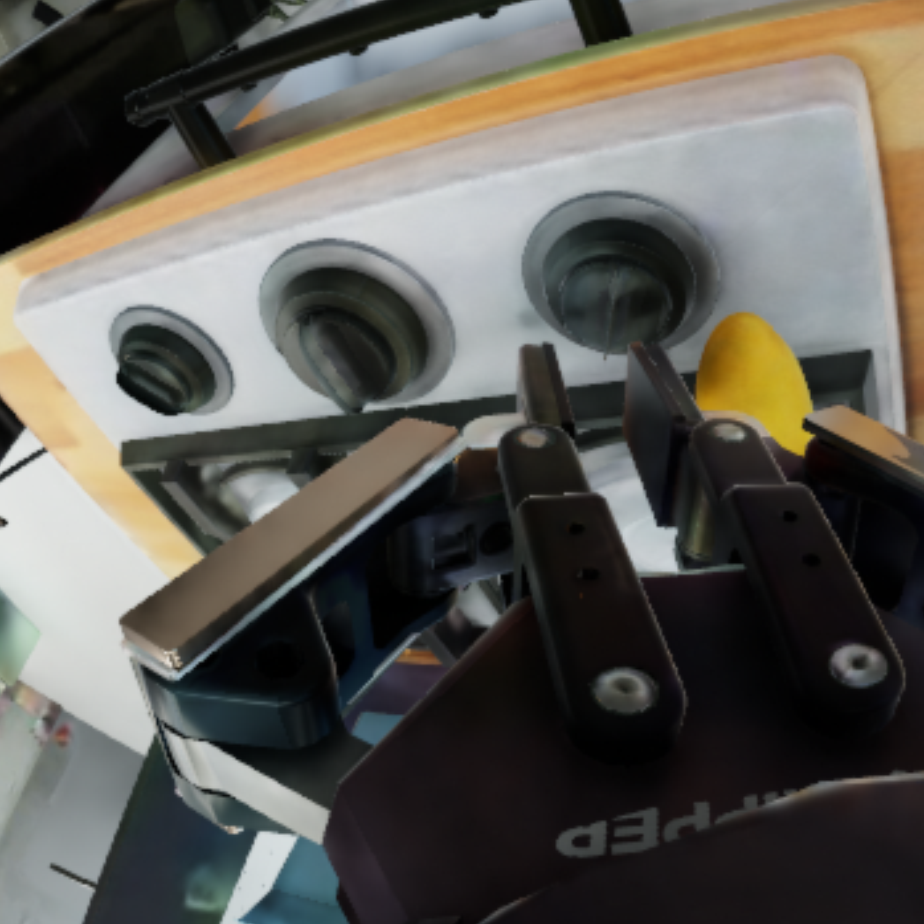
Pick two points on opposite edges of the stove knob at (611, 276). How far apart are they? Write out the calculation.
Real size ≈ 3.6 cm
Opposite edges: (566, 231), (669, 334)
Apparent size = √((669 - 566)² + (334 - 231)²) = 146 px
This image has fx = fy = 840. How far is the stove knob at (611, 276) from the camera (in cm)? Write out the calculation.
Distance from the camera = focal length × real size / apparent size = 840 × 3.6 / 146 = 20.7 cm
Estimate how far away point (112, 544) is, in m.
1.76
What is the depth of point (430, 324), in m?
0.23
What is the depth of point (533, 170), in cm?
19.3
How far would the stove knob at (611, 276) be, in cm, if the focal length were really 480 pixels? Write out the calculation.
Distance from the camera = focal length × real size / apparent size = 480 × 3.6 / 146 = 11.8 cm
